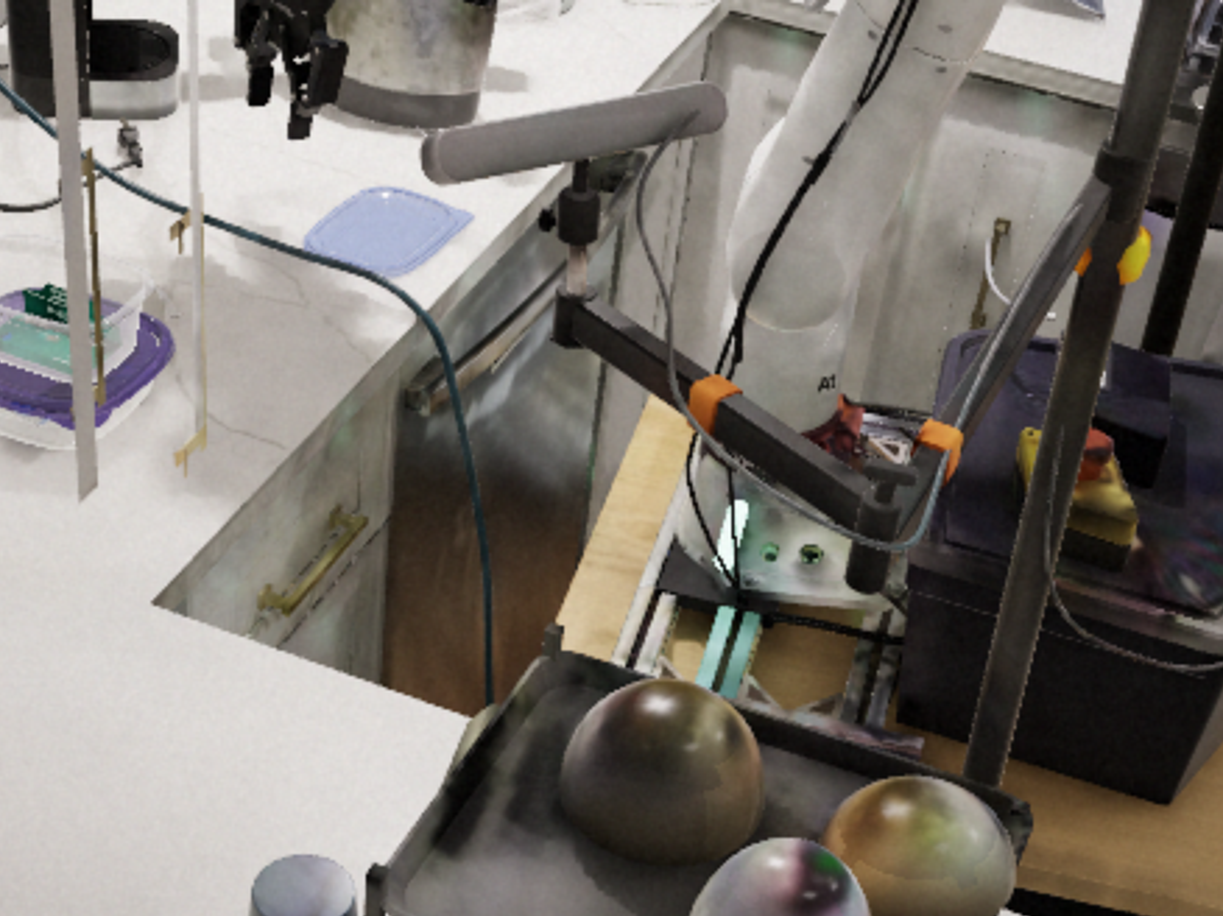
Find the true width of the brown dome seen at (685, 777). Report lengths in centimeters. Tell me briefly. Approximately 10.7cm.
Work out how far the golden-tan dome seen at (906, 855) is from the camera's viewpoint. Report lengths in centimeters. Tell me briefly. About 108.3cm.
